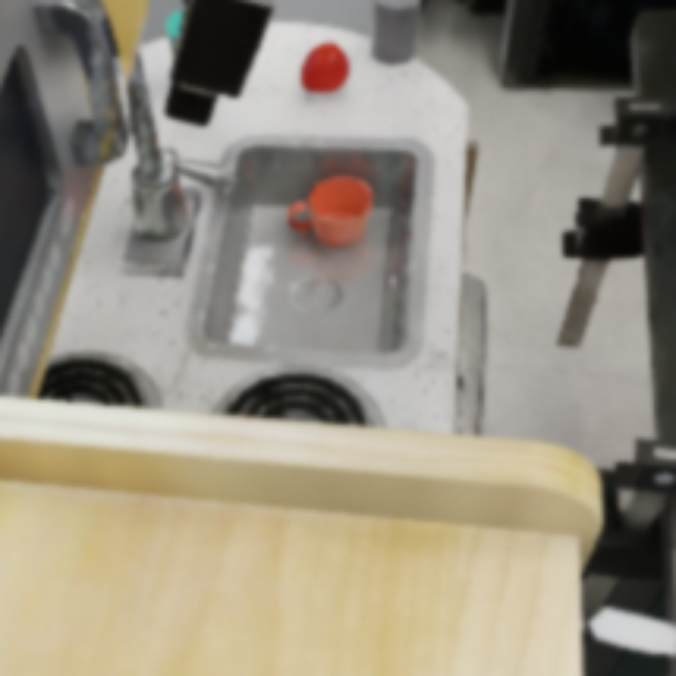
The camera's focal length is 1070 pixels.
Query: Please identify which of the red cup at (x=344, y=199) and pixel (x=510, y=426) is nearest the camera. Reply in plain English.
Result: Comparing the red cup at (x=344, y=199) and pixel (x=510, y=426), the smaller distance from the camera belongs to the red cup at (x=344, y=199).
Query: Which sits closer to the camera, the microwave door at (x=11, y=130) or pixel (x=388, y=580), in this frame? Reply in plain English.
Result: Weighing the microwave door at (x=11, y=130) against pixel (x=388, y=580) for camera distance, the nearer is pixel (x=388, y=580).
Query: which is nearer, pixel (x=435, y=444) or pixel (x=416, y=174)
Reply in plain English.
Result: Of pixel (x=416, y=174) and pixel (x=435, y=444), the one nearer the lens is pixel (x=435, y=444).
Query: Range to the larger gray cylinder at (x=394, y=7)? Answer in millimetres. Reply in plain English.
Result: From the viewpoint of this photo, the larger gray cylinder at (x=394, y=7) is 998mm away.
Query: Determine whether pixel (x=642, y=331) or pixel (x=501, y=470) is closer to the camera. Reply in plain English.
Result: Of pixel (x=642, y=331) and pixel (x=501, y=470), the one in front from the camera's view is pixel (x=501, y=470).
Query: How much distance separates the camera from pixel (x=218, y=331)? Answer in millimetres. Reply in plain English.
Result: The camera is separated from pixel (x=218, y=331) by 901mm.
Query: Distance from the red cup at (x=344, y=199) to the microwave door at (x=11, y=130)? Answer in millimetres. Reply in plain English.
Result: The segment joining the microwave door at (x=11, y=130) and the red cup at (x=344, y=199) has a length of 535mm.
